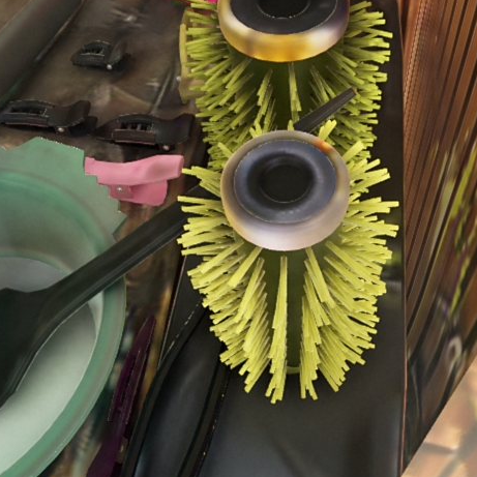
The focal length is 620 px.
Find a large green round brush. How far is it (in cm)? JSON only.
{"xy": [272, 65], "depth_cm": 18.6}
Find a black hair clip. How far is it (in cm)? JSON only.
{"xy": [75, 122], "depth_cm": 30.7}
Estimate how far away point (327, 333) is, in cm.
18.4
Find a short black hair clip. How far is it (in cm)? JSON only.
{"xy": [108, 54], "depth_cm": 34.3}
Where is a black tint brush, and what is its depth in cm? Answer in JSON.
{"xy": [17, 335], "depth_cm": 22.0}
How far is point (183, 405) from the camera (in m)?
0.21
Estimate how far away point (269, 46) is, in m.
0.18
